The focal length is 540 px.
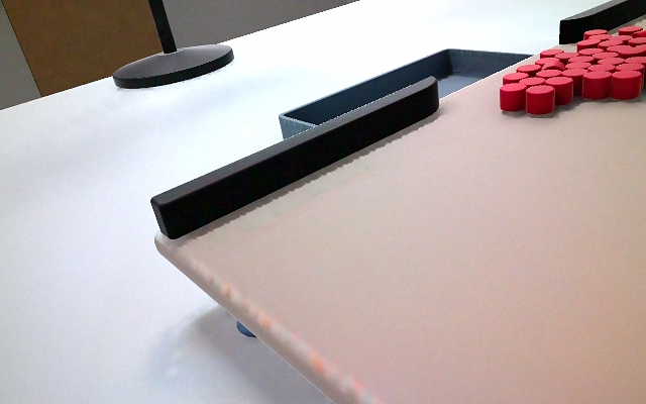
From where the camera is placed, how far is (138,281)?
12.2cm

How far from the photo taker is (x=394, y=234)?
0.087 metres

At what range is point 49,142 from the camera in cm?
23.4

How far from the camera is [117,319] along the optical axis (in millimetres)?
110

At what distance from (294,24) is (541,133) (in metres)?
0.320

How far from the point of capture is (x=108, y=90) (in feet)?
1.013

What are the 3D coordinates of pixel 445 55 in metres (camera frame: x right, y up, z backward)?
(0.048, 0.058, -0.213)

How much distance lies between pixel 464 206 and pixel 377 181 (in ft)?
0.066

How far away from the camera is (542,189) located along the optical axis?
0.092 meters

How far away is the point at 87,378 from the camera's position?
96 millimetres

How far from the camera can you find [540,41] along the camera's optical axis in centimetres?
24.2

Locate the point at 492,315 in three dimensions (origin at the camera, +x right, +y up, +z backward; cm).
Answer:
(2.1, -1.4, -6.7)

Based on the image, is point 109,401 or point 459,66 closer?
point 109,401

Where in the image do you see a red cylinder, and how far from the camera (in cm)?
(574, 75), 12.4 cm

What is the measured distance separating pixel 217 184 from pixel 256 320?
3.3 centimetres

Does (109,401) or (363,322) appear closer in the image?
(363,322)

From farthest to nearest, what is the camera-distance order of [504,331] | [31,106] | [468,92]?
[31,106], [468,92], [504,331]

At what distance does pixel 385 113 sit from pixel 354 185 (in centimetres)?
2.5
